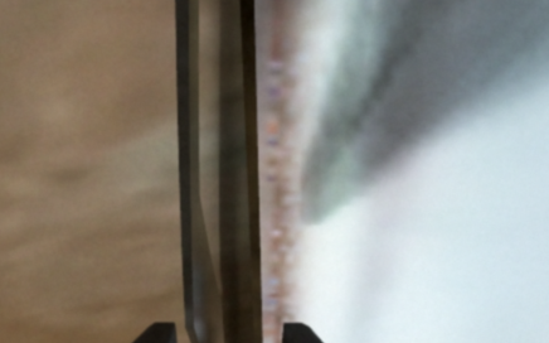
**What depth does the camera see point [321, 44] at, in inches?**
Roughly 3.4 inches from the viewpoint.

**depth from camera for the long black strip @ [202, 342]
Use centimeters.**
Maybe 12.1 centimeters.

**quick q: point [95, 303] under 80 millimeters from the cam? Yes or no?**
no

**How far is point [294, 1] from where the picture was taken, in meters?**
Roughly 0.082 meters.

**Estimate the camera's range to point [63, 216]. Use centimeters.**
Estimated at 15.1 centimeters.

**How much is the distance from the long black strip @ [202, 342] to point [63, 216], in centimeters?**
Around 4.6 centimeters.

